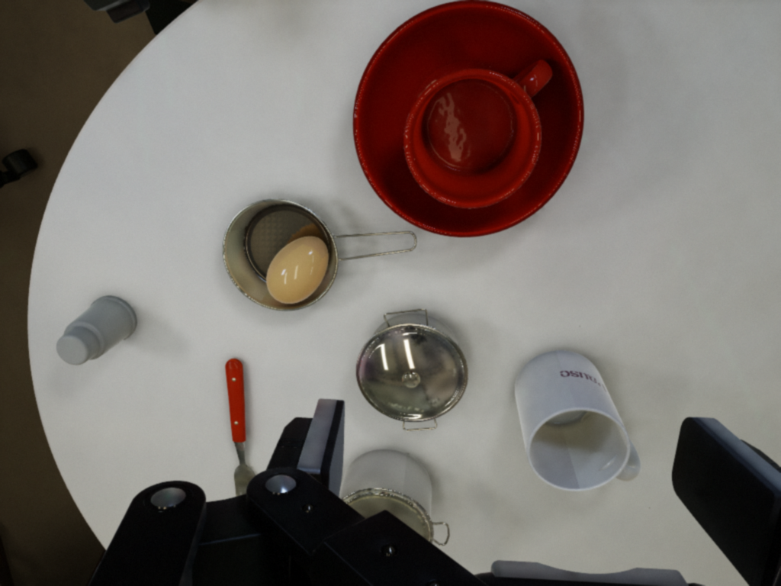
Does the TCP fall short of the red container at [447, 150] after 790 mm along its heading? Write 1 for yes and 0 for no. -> 0
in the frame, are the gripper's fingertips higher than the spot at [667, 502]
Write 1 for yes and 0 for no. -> 1.
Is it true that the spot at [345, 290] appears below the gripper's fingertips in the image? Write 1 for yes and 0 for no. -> 0.
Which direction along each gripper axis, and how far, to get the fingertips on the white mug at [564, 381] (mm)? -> Right by 110 mm, down by 120 mm, forward by 303 mm.
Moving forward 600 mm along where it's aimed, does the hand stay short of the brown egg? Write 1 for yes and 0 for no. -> 0
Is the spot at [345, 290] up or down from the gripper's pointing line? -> Down.
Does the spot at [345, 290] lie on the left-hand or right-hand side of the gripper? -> Left.
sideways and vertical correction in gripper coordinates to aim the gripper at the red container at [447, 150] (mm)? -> Right by 13 mm, up by 65 mm.
